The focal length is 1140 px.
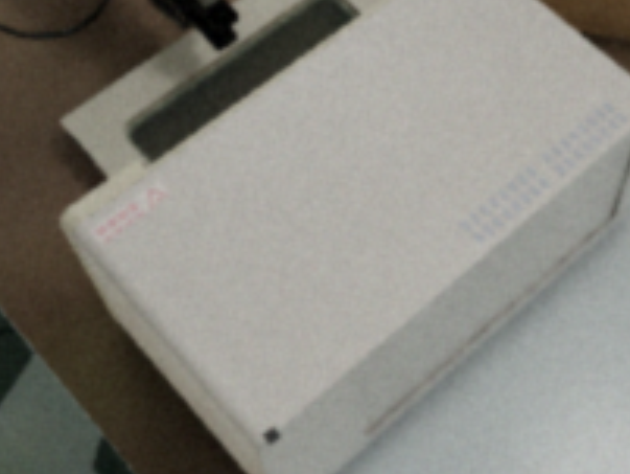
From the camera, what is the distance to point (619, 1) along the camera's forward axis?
0.981 m

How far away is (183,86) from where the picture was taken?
100.3 centimetres

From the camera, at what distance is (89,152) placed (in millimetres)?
970

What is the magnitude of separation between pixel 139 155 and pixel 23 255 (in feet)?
0.418

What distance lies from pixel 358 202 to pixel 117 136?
0.294 m

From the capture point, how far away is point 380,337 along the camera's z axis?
28.35 inches

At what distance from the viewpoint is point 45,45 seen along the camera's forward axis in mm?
1075

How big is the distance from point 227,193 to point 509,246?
0.194 metres

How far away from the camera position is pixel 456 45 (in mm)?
818

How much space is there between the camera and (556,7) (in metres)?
1.008

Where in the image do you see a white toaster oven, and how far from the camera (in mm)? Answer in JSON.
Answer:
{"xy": [315, 302], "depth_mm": 734}

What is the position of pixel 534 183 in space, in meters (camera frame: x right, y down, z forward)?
(0.149, -0.036, 0.762)

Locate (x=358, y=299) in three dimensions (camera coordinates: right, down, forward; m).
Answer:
(0.029, 0.040, 0.733)

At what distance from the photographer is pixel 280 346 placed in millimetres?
722
